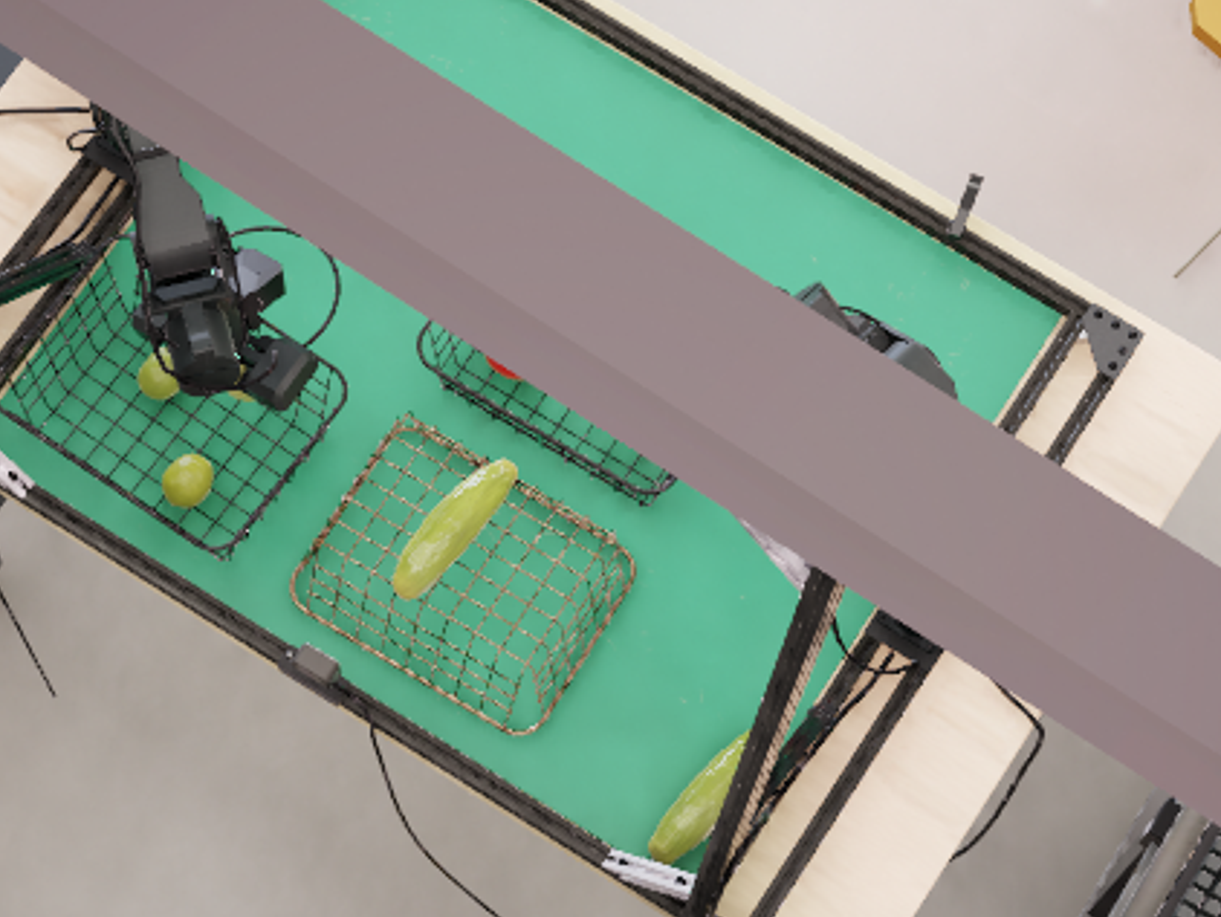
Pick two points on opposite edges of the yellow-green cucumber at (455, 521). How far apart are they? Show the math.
Physical span ~ 16.5 cm
Opposite edges: (397, 595), (505, 460)
Span in pixels = sqrt((505 - 397)**2 + (595 - 460)**2) = 173 px
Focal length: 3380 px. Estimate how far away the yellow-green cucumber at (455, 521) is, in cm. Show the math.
Depth = focal length * physical span / span in pixels = 3380 * 16.5 / 173 = 322.4 cm
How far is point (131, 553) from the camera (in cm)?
327.4
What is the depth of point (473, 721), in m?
3.250
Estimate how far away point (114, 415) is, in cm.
332.7
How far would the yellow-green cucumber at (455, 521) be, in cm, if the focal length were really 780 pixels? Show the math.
Depth = focal length * physical span / span in pixels = 780 * 16.5 / 173 = 74.4 cm
